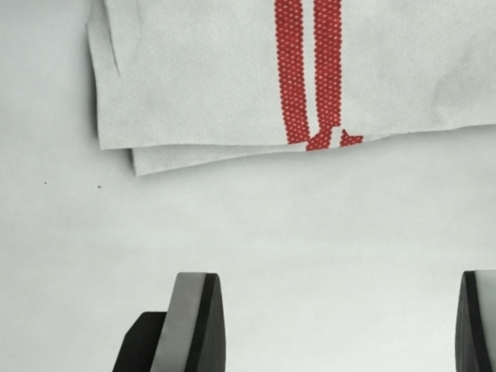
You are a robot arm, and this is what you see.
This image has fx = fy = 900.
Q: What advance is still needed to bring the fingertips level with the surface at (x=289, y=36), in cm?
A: 17.6 cm
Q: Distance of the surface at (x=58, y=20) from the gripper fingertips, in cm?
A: 18.6 cm
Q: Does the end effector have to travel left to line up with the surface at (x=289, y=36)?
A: Yes
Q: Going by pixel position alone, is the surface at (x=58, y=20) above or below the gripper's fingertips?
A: Above
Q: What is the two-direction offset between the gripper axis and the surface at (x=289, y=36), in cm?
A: Left by 1.9 cm, then down by 2.6 cm
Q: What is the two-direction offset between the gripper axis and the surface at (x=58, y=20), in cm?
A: Left by 9.6 cm, then down by 1.2 cm
